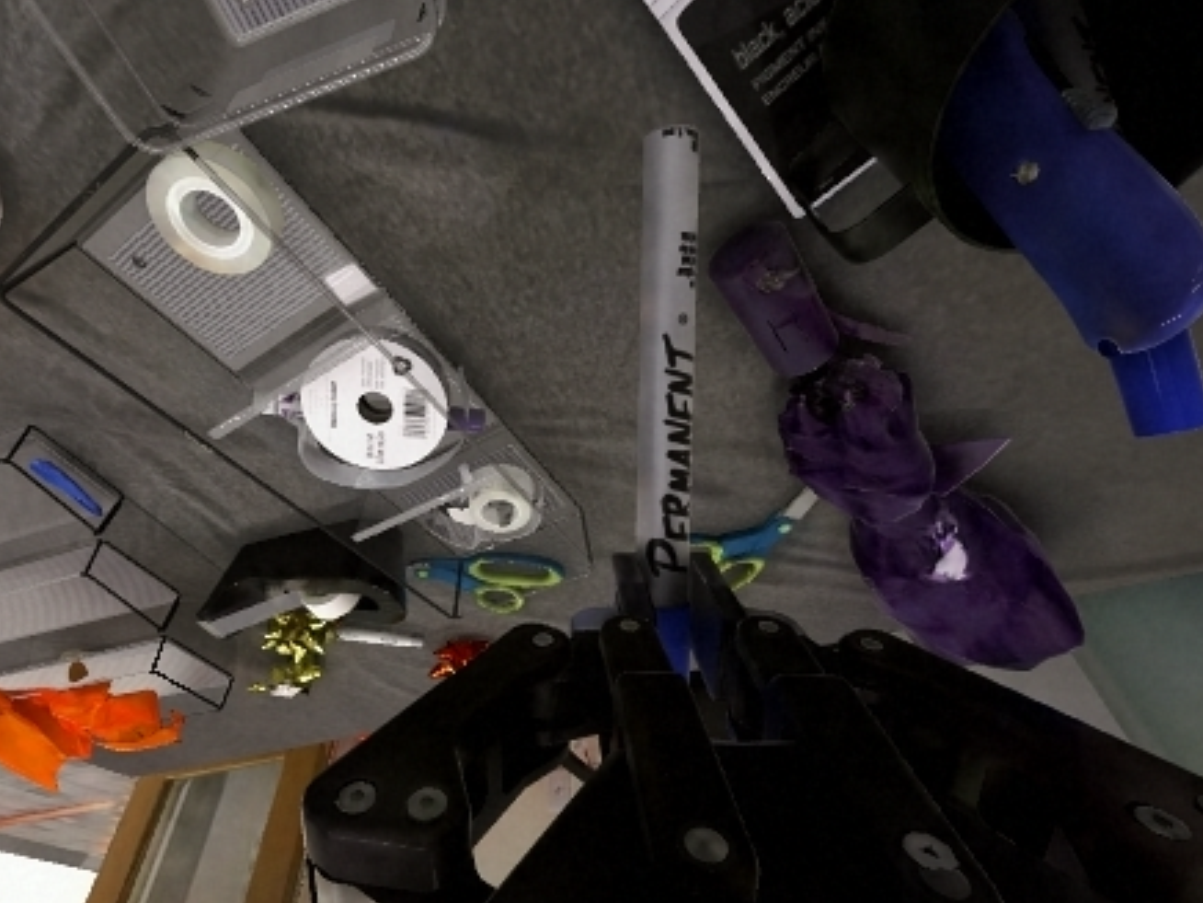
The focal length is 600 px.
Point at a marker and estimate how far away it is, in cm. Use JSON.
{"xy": [680, 175], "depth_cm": 14.2}
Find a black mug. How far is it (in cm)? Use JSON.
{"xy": [1187, 42], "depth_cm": 16.6}
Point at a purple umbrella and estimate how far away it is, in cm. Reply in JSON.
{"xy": [969, 575], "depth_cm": 39.7}
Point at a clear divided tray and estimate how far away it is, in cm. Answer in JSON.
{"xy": [26, 606], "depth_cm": 47.9}
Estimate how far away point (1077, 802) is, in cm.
8.5
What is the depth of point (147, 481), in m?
0.435
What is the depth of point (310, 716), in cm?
74.1
